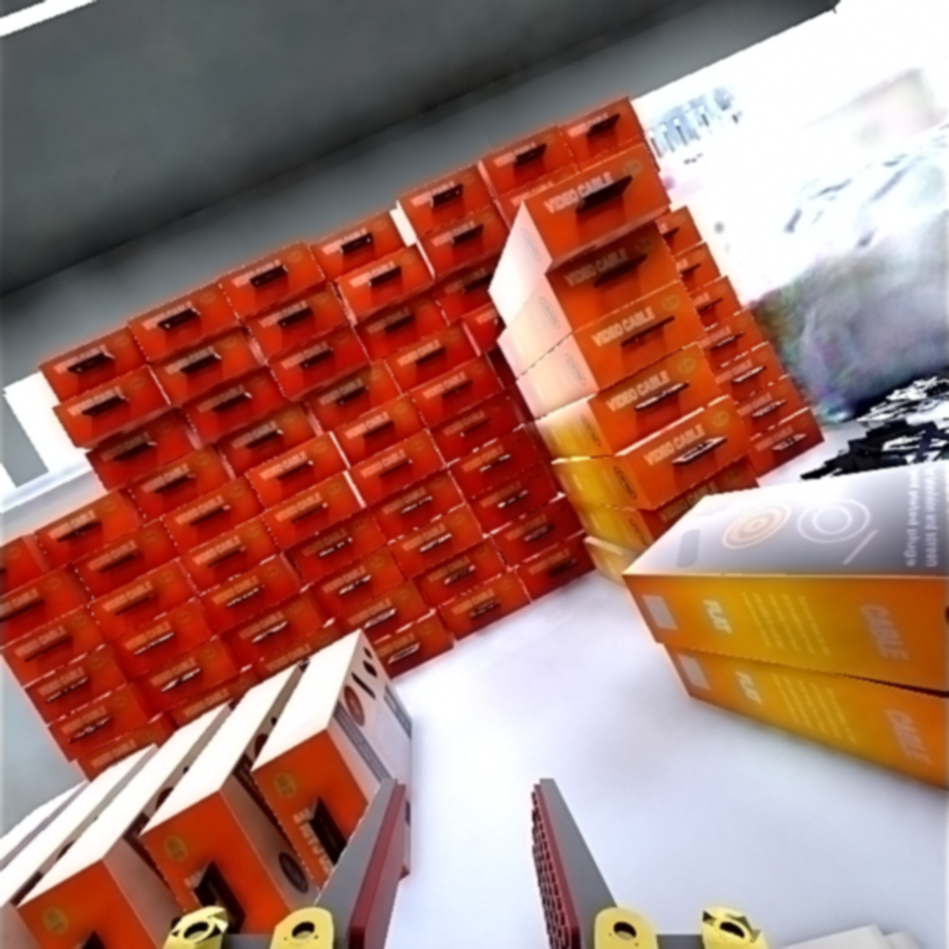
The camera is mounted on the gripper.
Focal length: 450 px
1. How far does the TCP still need to travel forward to reach the level of the video cable box at x=675, y=470? Answer in centimeters.
17.1 cm
2. Shift the hand to face the orange box at x=777, y=561: how much over and up or down? Answer in centimeters.
13.2 cm right and 7.9 cm up
3. Which lies nearer to the arm's fingertips, the surface at x=114, y=825 or the surface at x=923, y=665?
the surface at x=923, y=665
4. Determine the lateral and vertical displacement of the end effector required to align it with the video cable box at x=675, y=470 in the tool frame. Answer in centimeters.
15.0 cm right and 13.9 cm up
5. Determine if the end effector, advanced 9 cm along its pointing direction, would still be short of the orange box at x=777, y=561. Write 1 for yes and 0 for no.
0
6. The surface at x=88, y=832: does the gripper go up or down in its camera picture to point straight at it?
down
7. Along the viewing direction, how far away is the surface at x=88, y=832? Answer in centimeters.
27.5 cm
